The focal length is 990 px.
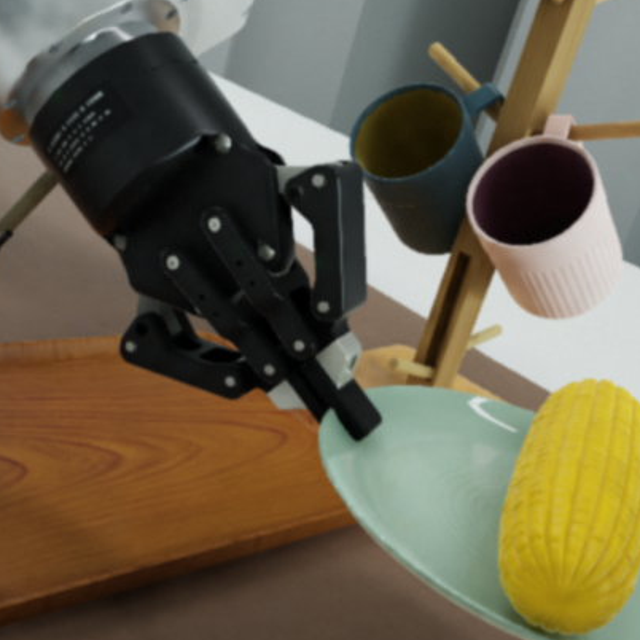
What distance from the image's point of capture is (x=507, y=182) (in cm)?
63.6

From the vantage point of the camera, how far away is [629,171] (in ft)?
7.110

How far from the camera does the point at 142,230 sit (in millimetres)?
407

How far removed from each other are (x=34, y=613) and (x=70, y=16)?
0.772 ft

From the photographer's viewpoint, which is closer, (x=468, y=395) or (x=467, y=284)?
(x=468, y=395)

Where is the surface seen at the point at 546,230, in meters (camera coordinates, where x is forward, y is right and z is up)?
(0.682, 0.157, 0.062)

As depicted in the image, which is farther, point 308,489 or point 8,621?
point 308,489

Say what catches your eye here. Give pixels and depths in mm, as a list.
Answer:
- pink mug (558, 193): 653 mm
- yellow corn (583, 562): 284 mm
- dark blue mug (419, 161): 734 mm

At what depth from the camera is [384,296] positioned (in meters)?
0.929

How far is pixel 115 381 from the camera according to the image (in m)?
0.618

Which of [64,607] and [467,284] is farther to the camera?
[467,284]

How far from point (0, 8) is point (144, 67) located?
5.5cm

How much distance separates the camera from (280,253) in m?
0.390

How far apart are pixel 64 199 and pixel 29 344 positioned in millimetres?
369

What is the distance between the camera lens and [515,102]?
640mm

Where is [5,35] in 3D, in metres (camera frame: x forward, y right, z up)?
(0.375, -0.115, 0.103)

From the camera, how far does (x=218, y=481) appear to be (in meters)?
0.541

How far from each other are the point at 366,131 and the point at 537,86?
121 mm
